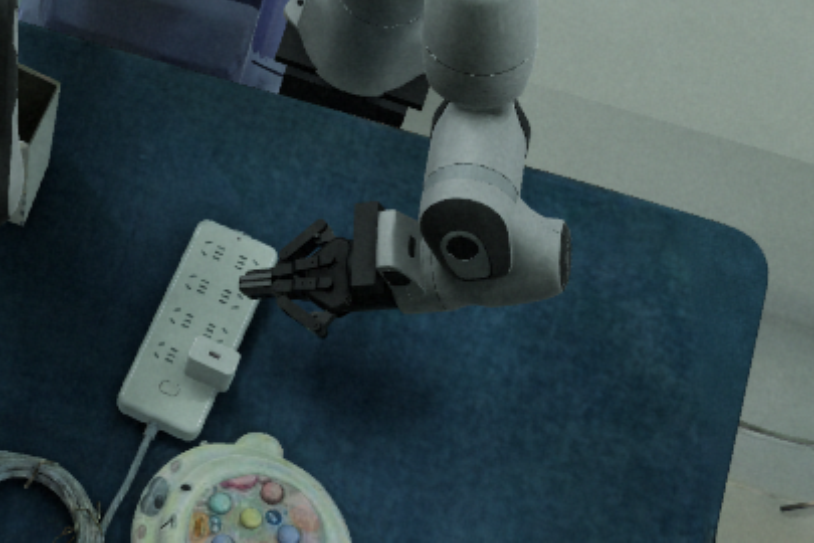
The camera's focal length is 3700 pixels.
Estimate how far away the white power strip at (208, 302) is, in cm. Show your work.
Physical size ≈ 24.6 cm
Edge pixels: (148, 436), (241, 231)
Size in the image = √((241 - 148)² + (436 - 231)²) = 225 px
Depth = focal length · physical size / size in the image = 3700 · 24.6 / 225 = 404.5 cm
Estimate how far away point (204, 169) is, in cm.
398.1
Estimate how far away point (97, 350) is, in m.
3.875
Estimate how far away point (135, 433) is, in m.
3.837
